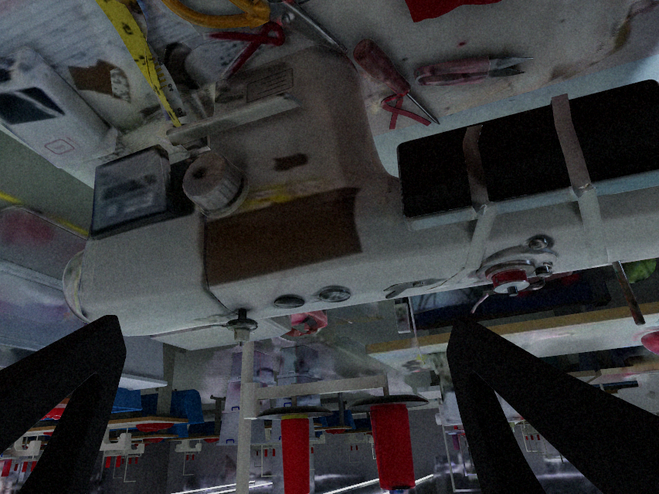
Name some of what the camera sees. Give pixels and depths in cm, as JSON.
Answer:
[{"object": "pink thread snips", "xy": [467, 74], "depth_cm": 39.9}, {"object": "long flat bar", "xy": [245, 115], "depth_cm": 32.5}, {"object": "orange handled scissors", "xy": [295, 15], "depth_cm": 33.4}, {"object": "reddish tool handle", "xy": [378, 70], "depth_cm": 36.8}, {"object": "white thread stand", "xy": [252, 396], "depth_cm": 61.5}, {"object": "white electronic gadget", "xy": [15, 98], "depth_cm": 35.0}]

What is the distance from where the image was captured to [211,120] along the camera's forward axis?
0.327 m

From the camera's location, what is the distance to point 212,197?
0.303 metres

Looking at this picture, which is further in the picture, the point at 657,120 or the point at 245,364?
the point at 245,364

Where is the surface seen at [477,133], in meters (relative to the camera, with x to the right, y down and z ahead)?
(0.094, -0.073, 0.273)

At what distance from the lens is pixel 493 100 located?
17.45 inches

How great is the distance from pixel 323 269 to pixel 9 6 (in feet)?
1.031

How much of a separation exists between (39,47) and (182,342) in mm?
294

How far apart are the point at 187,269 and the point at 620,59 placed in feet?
1.444

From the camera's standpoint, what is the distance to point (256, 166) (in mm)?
331

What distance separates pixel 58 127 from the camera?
1.266 feet

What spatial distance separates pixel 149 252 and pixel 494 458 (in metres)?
0.304

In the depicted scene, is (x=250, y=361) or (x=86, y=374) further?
(x=250, y=361)

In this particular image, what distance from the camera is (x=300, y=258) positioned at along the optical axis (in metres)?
0.291

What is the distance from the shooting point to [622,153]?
0.230 metres

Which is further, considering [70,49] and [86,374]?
[70,49]

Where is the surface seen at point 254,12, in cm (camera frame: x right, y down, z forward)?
(-5.9, -18.2, 32.2)

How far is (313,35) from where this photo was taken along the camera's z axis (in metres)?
0.351
